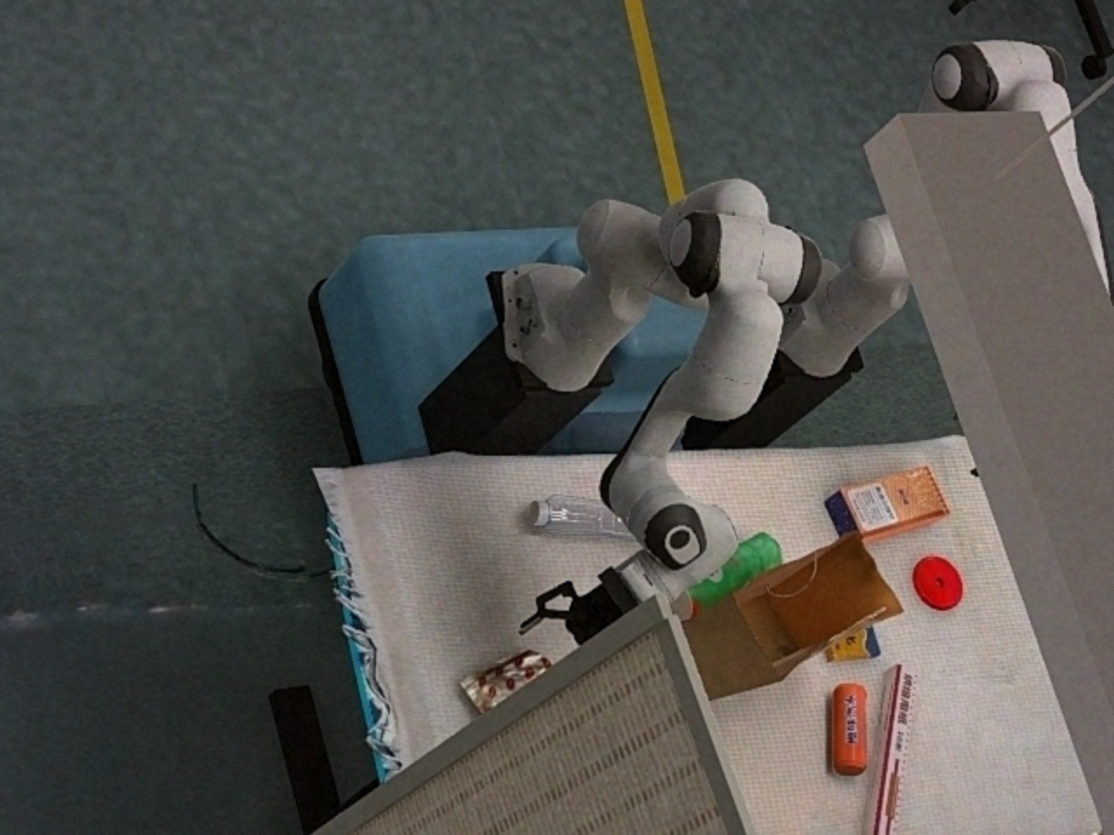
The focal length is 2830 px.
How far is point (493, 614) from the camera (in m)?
4.26
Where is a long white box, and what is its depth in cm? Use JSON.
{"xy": [900, 693], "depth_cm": 449.9}
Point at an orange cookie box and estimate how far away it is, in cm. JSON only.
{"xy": [897, 505], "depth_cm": 464.1}
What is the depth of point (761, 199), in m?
3.99
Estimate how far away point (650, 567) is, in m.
4.04
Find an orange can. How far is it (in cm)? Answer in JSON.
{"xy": [845, 717], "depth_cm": 442.2}
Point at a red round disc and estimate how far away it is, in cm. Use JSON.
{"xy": [942, 595], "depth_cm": 466.0}
